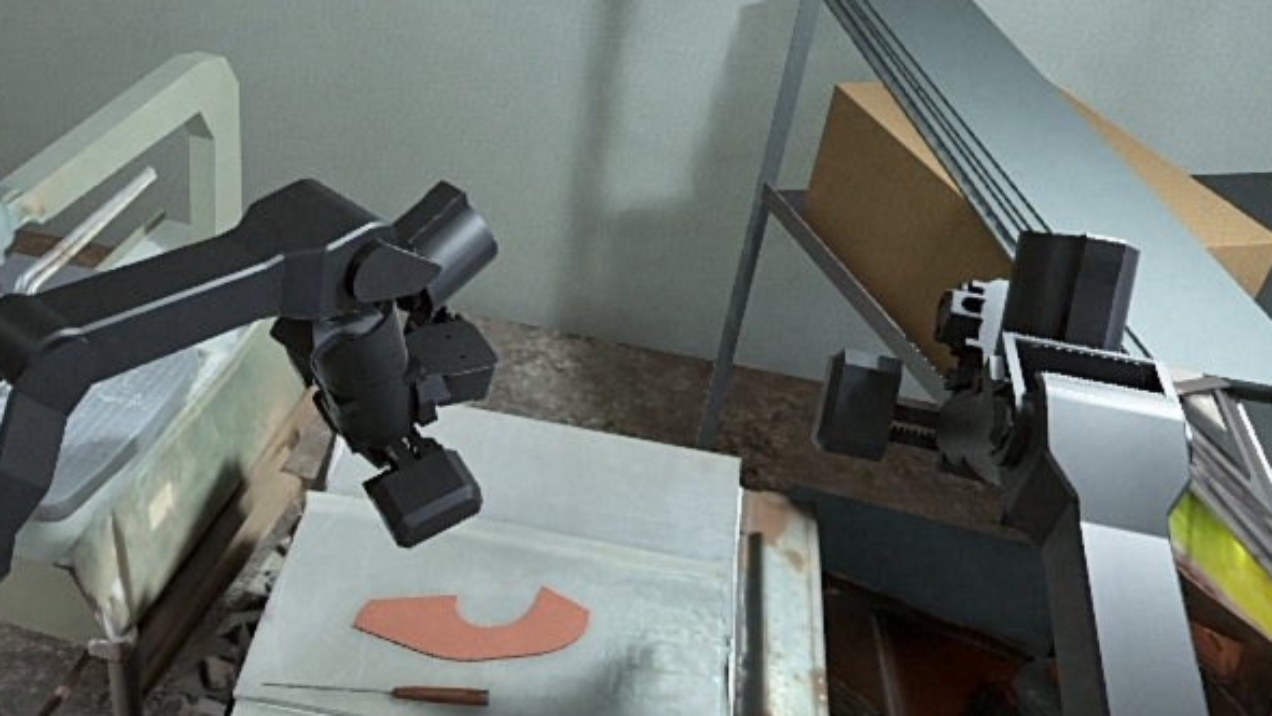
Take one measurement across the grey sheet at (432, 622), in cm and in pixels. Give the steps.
Real size: about 35.0 cm
Endpoints: (272, 593), (719, 674)
Size in pixels = sqrt((719 - 272)^2 + (674 - 593)^2) = 454 px
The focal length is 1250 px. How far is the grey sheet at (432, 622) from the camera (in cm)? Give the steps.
Distance = focal length * real size / size in pixels = 1250 * 35.0 / 454 = 96.4 cm
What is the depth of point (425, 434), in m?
1.128
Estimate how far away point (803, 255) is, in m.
1.976
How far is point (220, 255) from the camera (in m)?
0.642
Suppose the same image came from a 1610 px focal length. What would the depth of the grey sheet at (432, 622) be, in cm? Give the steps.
Distance = focal length * real size / size in pixels = 1610 * 35.0 / 454 = 124.1 cm
